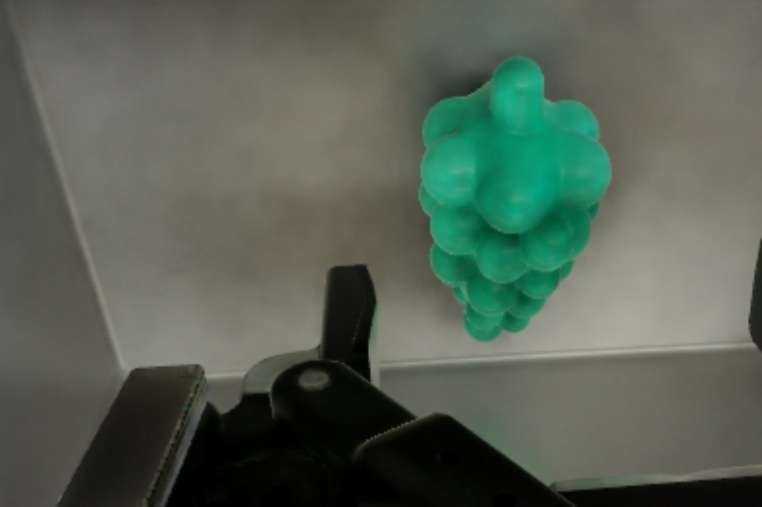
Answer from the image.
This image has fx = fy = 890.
fingertips to point (47, 332) - 119 mm
point (587, 396) distance from fingertips - 90 mm
left/right shift for point (610, 409) - 31 mm to the right
forward fingertip travel left to point (610, 409) - 52 mm
